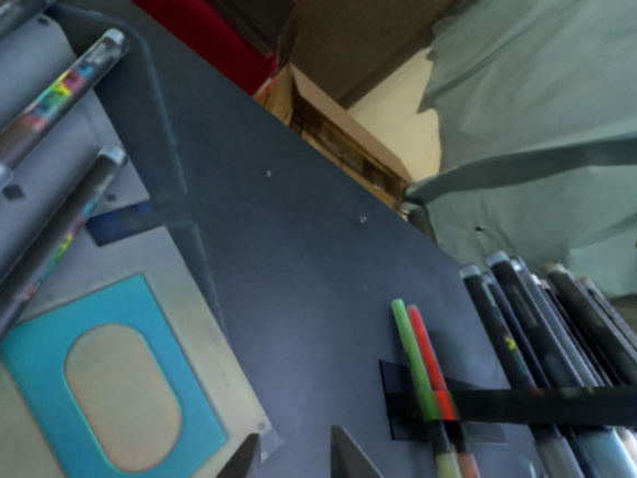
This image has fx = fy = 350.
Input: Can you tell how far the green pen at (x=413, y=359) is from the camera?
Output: 22.0 cm
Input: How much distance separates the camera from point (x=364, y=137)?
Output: 91.8 cm
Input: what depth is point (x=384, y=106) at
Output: 137.8 cm
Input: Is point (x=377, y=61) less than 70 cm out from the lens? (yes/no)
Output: no
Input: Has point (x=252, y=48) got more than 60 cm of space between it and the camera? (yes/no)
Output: yes
